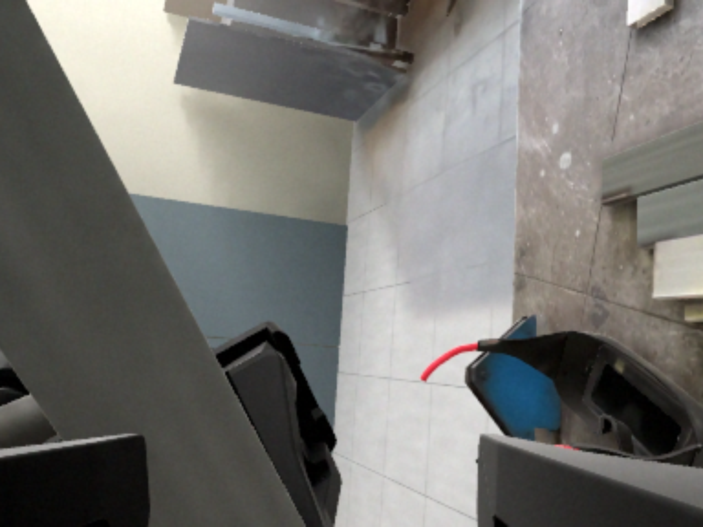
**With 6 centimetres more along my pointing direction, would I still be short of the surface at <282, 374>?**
Yes.

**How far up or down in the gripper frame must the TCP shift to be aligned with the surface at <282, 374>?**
Down by 33 millimetres.

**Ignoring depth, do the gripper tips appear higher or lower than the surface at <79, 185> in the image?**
Lower.

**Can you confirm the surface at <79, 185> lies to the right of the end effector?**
No.

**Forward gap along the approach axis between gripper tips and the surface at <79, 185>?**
48 millimetres.

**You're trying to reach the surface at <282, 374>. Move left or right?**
Left.

